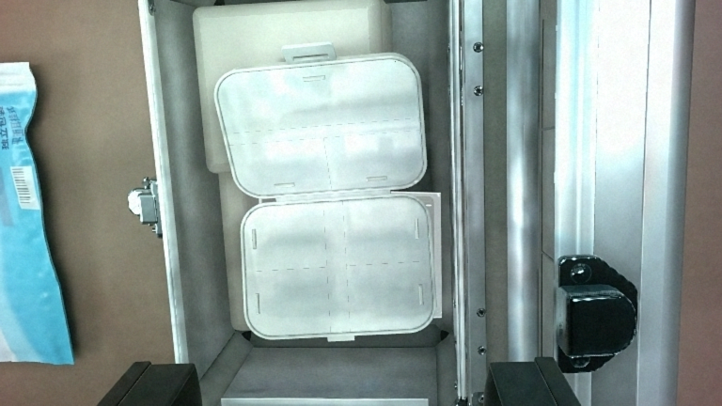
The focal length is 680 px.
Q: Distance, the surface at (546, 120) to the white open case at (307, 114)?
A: 4.9 in
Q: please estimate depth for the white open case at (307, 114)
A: 14.2 in
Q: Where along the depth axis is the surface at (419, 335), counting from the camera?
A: 18.8 in
